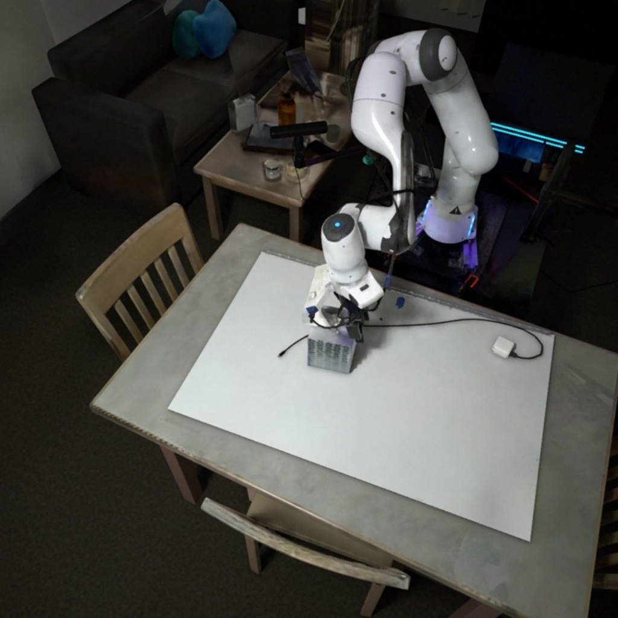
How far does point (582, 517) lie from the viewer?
3.972 feet

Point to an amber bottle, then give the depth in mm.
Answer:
(288, 117), 2489 mm

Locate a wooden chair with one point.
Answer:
(256, 514)

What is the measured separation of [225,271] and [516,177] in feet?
3.65

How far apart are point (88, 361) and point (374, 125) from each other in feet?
5.68

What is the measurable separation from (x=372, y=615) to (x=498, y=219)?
4.495 feet

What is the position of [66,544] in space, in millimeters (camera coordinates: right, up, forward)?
(-836, -813, 1873)

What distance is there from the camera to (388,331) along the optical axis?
1.52 m

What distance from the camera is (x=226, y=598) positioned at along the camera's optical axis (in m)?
1.78

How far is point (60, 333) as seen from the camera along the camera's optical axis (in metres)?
2.43

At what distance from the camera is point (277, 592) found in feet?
5.87

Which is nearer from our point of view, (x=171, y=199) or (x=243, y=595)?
(x=243, y=595)

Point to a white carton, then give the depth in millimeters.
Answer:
[246, 107], 2587 millimeters

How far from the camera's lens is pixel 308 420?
134.3cm

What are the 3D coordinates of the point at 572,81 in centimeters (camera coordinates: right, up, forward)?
(92.8, 80.1, 191.3)

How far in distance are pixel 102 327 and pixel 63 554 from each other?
0.91 m

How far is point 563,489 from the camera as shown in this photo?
1.25 m

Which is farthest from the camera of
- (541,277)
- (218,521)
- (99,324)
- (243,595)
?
(541,277)

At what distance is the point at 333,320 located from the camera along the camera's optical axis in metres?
1.35

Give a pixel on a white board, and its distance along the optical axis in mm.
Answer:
[486,407], 1373 mm
